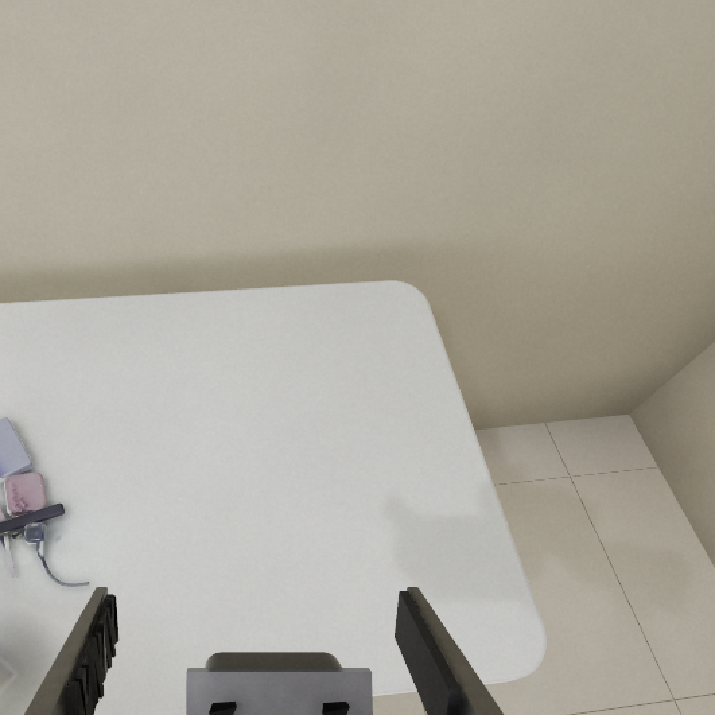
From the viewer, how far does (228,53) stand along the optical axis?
28.60 inches

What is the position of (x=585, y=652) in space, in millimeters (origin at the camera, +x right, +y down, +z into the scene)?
(532, 735, 1350)

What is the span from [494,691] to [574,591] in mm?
351

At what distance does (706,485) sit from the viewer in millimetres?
1619

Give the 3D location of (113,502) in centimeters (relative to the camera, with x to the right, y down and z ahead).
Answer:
(-30.8, 18.2, 60.0)

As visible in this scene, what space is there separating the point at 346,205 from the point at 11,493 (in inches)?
26.72

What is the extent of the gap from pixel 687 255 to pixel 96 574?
127.2 cm

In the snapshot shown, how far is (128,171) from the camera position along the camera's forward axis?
788mm

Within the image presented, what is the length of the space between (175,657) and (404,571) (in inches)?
11.19

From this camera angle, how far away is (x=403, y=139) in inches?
35.32

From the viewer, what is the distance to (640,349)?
156.4 centimetres

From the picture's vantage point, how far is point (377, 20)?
0.764 m

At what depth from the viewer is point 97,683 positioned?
130 millimetres

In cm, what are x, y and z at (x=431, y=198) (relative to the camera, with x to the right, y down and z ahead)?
(9.6, -24.2, 99.7)

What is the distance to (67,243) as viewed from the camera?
2.746 feet

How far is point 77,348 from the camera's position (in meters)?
0.737
